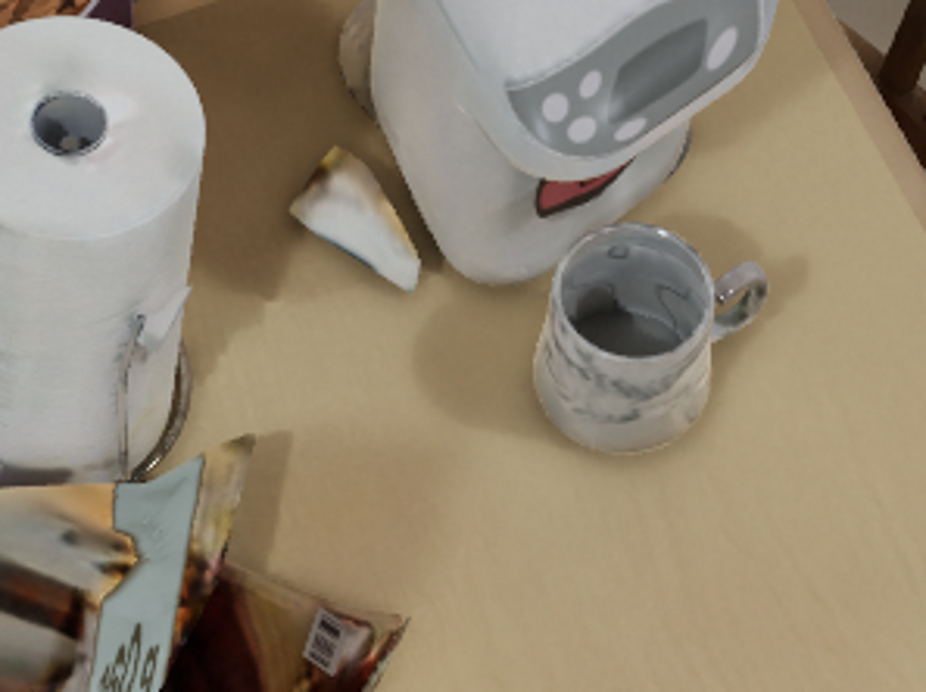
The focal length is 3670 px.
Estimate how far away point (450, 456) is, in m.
2.160
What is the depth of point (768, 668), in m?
2.107
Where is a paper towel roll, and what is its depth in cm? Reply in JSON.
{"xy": [57, 244], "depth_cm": 188.8}
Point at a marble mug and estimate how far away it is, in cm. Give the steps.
Location: (640, 294)
Endpoints: (599, 451), (678, 237)
Apparent span = √((678 - 599)² + (451 - 237)²) = 228 px
Physical span ≈ 13.6 cm
Depth = focal length × physical span / apparent span = 3670 × 13.6 / 228 = 218.9 cm
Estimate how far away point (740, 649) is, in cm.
211.2
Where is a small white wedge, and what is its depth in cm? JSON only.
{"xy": [350, 201], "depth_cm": 221.7}
